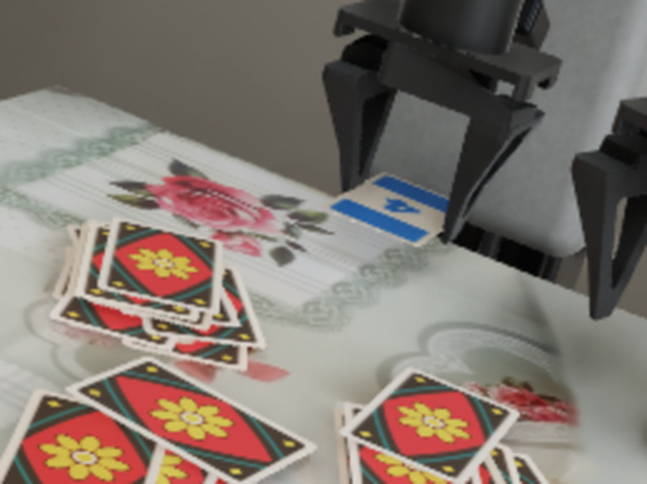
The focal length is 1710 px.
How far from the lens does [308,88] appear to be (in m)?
2.634

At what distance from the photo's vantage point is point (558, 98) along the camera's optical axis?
1.058 meters

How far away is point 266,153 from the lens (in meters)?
2.690

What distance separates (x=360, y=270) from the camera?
86.7 centimetres

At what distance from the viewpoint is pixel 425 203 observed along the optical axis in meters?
0.883

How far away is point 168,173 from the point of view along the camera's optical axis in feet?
3.040

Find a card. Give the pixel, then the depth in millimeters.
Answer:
(388, 200), 871 millimeters

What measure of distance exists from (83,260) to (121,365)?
0.083 meters

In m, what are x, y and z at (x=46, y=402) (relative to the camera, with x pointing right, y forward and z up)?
(-0.104, 0.646, -0.061)

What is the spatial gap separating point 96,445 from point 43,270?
0.161 m

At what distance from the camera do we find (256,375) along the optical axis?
2.379ft

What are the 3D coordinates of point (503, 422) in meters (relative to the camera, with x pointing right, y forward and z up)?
(0.077, 0.723, -0.077)

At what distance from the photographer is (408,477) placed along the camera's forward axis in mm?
662
